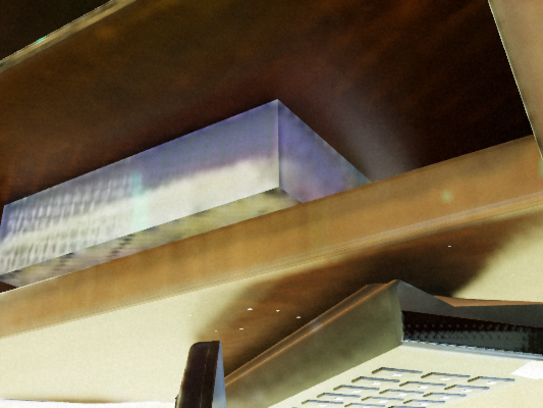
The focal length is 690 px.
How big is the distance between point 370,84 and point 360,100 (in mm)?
12

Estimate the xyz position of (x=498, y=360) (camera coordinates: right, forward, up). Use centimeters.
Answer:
(5.0, 15.1, -3.4)

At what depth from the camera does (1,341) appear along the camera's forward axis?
0.22 meters

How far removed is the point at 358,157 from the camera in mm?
350

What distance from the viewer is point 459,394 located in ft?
0.60

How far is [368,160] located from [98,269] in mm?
184

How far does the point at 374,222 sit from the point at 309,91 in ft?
0.50

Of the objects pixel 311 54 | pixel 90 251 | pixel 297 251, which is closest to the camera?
pixel 297 251

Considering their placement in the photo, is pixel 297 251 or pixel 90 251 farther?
pixel 90 251

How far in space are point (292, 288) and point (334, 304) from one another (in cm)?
1.8

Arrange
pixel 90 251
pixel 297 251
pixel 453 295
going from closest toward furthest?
pixel 297 251, pixel 453 295, pixel 90 251

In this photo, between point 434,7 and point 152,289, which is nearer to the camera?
point 152,289

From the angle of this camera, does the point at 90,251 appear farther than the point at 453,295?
Yes

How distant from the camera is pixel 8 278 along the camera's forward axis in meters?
0.38

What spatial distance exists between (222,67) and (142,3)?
0.150ft

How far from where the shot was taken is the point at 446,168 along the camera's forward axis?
0.15m

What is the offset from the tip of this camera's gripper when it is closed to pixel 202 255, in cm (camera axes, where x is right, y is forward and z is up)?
(-5.0, 1.5, 2.1)

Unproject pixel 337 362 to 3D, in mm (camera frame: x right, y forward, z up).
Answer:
(16, 162, -37)

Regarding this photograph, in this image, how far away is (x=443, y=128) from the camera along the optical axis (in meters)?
0.33

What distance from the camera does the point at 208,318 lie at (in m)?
0.20

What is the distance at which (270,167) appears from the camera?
29.1cm

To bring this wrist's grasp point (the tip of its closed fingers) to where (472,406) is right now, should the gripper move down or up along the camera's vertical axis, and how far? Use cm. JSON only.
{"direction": "down", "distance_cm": 6.5}

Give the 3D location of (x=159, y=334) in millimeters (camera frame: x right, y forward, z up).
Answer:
(-35, 218, -41)

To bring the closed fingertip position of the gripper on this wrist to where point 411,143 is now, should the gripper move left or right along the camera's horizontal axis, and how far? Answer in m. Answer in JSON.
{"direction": "right", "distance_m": 0.037}

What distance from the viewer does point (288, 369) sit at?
18.7cm

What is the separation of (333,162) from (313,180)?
0.093 ft

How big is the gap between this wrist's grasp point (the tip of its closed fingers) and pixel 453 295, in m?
0.03
